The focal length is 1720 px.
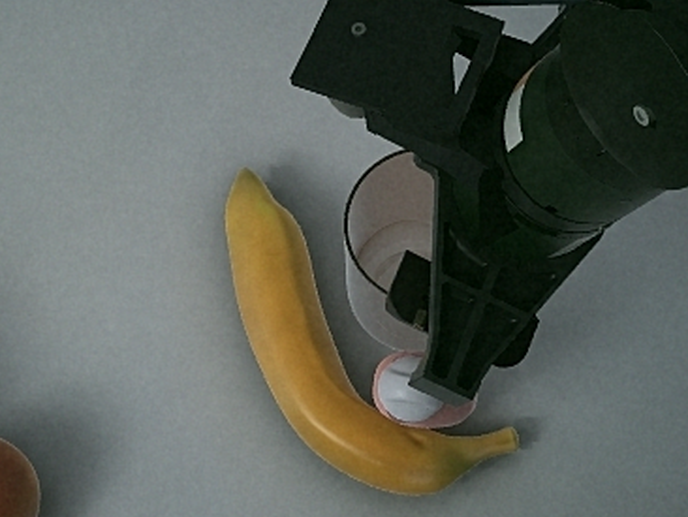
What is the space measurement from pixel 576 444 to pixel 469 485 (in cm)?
5.5

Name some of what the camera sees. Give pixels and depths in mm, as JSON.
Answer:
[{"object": "yellow banana", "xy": [264, 271], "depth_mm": 818}]

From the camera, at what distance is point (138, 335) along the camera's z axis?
85.5cm

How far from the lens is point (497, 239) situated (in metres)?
0.581

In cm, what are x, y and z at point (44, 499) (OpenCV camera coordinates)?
(-14.5, 11.6, 83.2)

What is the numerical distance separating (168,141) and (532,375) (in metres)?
0.221

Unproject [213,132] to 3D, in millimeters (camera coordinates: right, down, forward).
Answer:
(-67, -65, 886)

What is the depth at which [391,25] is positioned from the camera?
574 millimetres

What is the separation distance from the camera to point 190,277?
2.831 feet

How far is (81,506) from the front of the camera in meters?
0.830

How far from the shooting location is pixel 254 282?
0.818 meters

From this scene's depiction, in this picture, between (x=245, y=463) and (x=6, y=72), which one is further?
(x=6, y=72)

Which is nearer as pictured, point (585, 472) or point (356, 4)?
point (356, 4)

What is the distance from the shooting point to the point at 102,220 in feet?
2.869

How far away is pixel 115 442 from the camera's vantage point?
83.9 cm

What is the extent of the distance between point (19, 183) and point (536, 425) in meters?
0.290

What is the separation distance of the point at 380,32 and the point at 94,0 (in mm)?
375

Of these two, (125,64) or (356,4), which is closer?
(356,4)
